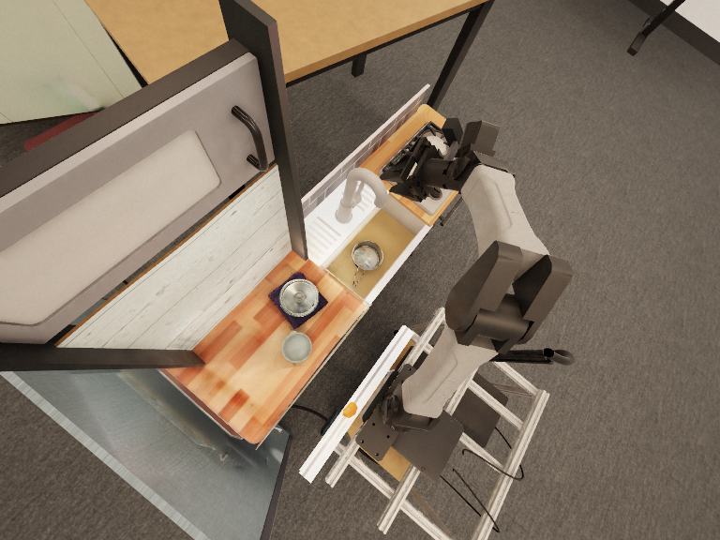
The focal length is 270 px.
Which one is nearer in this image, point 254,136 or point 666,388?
point 254,136

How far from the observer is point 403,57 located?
1.76 meters

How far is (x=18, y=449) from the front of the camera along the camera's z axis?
0.89 meters

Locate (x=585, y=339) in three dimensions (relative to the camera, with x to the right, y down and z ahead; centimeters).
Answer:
(116.1, 36.0, 138.6)

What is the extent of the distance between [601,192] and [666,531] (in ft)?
5.70

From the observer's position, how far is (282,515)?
3.142 ft

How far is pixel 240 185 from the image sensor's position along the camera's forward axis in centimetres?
35.0

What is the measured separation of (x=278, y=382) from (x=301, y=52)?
782 millimetres

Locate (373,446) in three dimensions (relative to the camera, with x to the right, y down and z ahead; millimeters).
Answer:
(29, 371, 565)

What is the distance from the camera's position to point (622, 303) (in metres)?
1.50

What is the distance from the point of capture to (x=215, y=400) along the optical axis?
22.67 inches

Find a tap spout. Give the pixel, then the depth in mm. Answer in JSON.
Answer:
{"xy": [363, 177], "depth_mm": 551}

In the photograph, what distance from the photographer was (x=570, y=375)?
131.3cm

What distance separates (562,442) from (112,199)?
170.6 cm

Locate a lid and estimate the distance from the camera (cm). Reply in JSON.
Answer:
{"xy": [301, 296], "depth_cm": 64.8}

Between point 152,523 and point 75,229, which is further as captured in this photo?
point 152,523

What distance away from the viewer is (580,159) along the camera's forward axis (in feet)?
5.83

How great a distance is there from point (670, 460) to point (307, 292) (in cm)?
191.6

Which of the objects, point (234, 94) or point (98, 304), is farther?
point (98, 304)

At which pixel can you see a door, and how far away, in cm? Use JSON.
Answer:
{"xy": [85, 242], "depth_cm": 23.4}

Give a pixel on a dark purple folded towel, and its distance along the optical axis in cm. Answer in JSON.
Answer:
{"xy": [290, 319], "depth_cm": 64.1}
